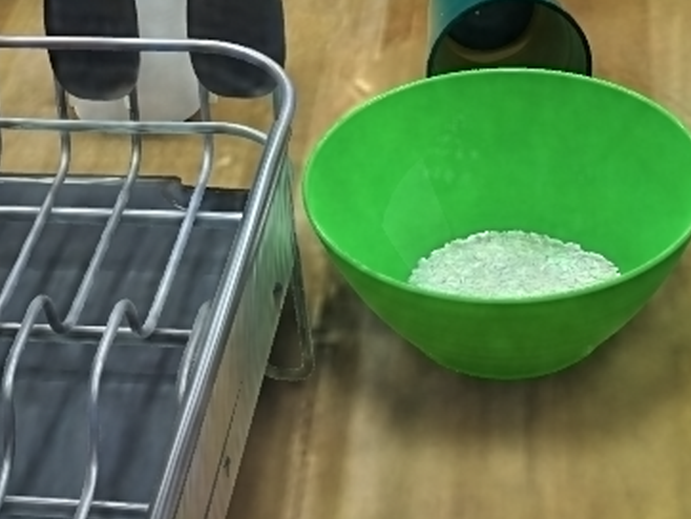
The gray dish rack @ 58,355 is how far from the camera? Roughly is fine. Reply in plain English.
=> The gray dish rack @ 58,355 is at a depth of 74cm.
From the viewpoint of this shot, is the bright green bowl @ 529,166 under 50cm away? (yes/no)
=> no
Distance between the gray dish rack @ 58,355 and the bright green bowl @ 529,166 please
Roughly is fine. Reply in plain English.
=> The real-world distance between the gray dish rack @ 58,355 and the bright green bowl @ 529,166 is approximately 22cm.
